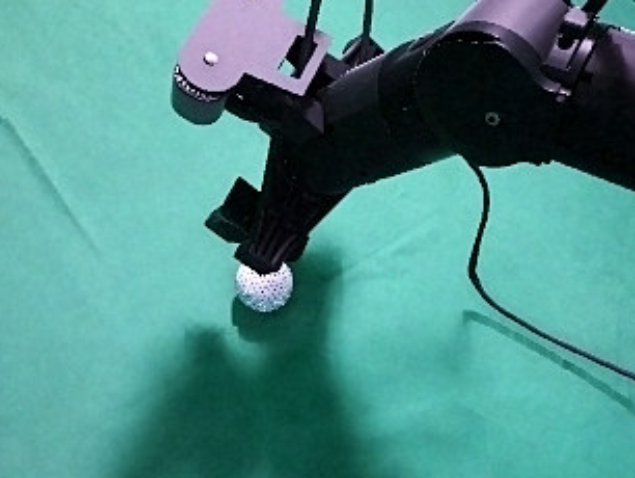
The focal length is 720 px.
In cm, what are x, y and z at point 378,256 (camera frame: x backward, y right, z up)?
(-56.3, 4.9, -1.4)

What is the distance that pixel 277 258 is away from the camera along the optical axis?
40.0 cm

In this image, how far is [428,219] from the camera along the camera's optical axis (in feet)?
1.902

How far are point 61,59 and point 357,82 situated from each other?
1.087ft

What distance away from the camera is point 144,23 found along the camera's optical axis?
617 mm

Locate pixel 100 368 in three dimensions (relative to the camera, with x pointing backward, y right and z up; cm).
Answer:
(-50.9, -14.7, -9.0)

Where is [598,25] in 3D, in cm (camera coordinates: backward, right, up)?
(-27.8, 10.9, 8.2)

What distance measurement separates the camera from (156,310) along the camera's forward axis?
0.529m

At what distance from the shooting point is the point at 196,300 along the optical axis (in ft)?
1.755

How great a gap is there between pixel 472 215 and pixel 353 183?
218 millimetres

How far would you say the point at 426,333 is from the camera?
1.779 ft

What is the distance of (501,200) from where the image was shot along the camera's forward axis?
594 mm

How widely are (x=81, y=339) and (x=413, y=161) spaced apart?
0.945 ft

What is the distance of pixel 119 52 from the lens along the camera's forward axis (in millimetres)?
605

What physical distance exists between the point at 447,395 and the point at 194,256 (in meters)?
0.214

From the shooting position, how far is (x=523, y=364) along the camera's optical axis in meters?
0.542

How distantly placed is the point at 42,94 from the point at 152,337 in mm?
207
